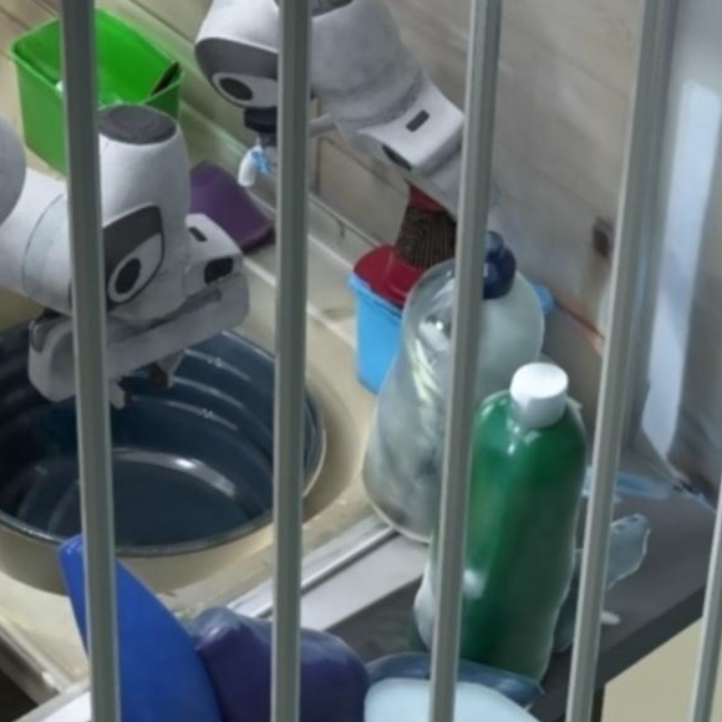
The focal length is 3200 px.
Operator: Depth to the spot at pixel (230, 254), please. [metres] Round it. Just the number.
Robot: 2.7
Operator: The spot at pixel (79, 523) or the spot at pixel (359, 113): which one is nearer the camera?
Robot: spot at pixel (359, 113)
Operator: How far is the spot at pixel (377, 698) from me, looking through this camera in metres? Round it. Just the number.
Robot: 2.4
